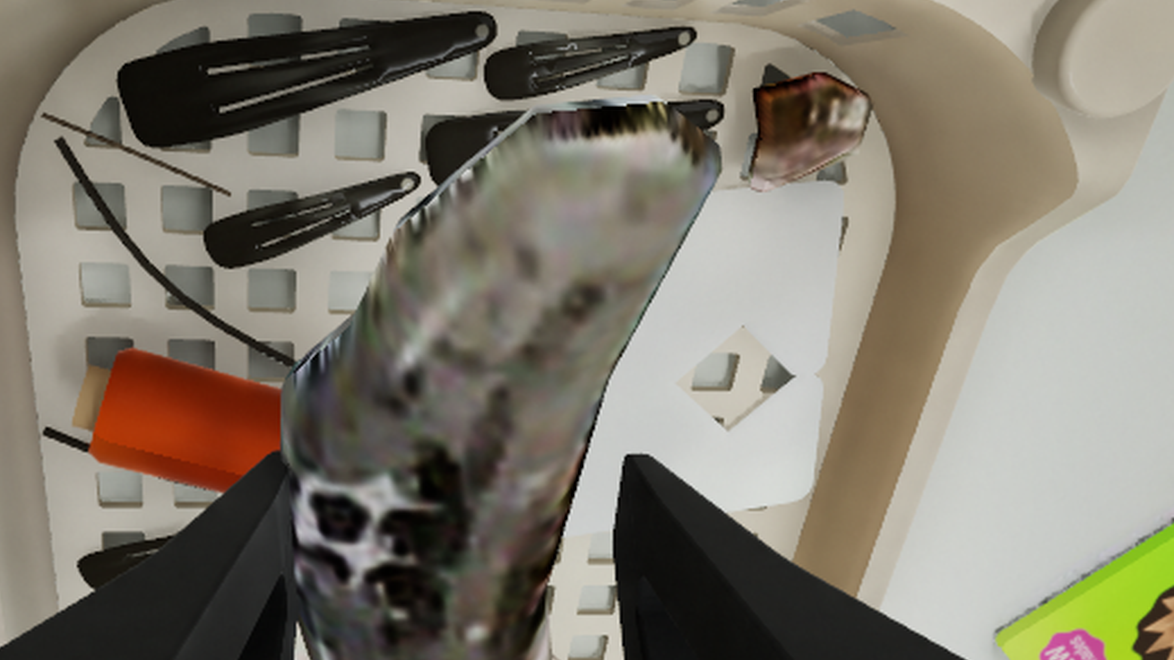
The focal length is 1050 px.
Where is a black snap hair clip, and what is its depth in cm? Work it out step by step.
Pixel: (505, 73)
Edges: (484, 80), (696, 37)
Size in the image = sqrt((696 - 484)^2 + (80 - 37)^2) = 216 px
True size ≈ 3.5 cm
Distance = focal length * true size / size in the image = 1050 * 3.5 / 216 = 17.0 cm
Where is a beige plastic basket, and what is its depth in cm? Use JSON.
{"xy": [1066, 39], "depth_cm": 13.5}
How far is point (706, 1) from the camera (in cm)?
15.3
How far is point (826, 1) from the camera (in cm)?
14.7
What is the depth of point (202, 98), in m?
0.164
